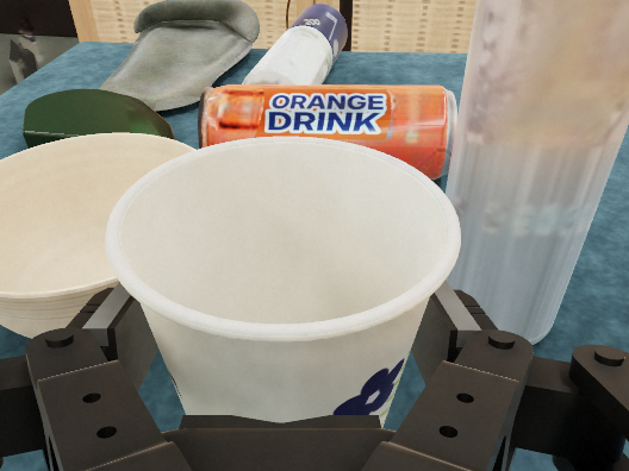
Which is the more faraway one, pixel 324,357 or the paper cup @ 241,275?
the paper cup @ 241,275
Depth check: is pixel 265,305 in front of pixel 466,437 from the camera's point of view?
no
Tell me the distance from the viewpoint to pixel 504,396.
about 81 millimetres
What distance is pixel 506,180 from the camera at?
about 188 millimetres
